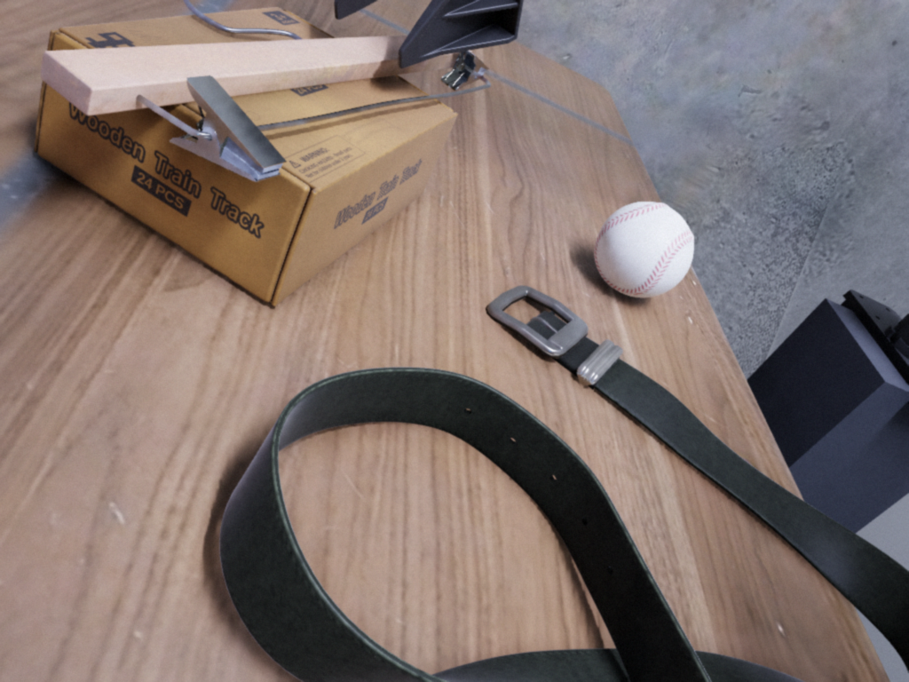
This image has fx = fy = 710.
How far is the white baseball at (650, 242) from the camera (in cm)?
49.5
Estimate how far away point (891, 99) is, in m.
1.074
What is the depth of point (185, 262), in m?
0.346
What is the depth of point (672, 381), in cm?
47.5
